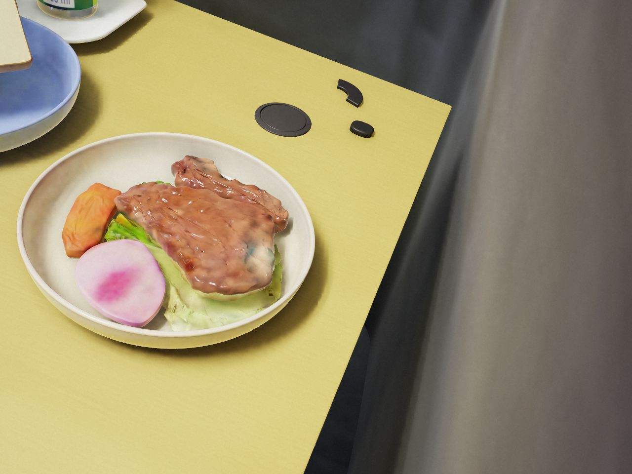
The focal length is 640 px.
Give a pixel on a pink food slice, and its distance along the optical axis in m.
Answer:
(133, 298), 0.425 m

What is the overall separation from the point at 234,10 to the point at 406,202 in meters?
0.798

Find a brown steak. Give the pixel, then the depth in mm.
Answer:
(194,219), 468 mm

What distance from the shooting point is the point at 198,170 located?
1.716ft

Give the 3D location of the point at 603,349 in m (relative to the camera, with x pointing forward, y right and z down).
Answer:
(0.158, 0.071, 0.028)

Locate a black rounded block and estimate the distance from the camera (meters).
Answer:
[365,128], 0.659 meters

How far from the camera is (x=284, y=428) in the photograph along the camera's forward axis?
40.4cm

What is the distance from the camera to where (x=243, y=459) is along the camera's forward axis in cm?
38.4

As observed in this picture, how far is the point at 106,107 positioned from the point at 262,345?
0.296 metres

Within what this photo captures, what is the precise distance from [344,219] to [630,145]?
0.378 metres

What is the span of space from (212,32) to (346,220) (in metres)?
0.325

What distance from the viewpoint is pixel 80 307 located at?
427mm

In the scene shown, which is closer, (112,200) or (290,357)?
(290,357)

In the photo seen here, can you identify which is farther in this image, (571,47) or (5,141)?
(5,141)

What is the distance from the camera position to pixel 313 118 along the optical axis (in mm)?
662

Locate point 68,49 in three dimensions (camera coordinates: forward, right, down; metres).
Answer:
(0.594, -0.228, -0.173)

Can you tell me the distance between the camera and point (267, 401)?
1.364 feet

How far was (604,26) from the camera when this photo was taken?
25.9cm

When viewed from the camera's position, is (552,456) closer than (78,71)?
Yes

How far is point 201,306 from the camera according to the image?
44.7 centimetres
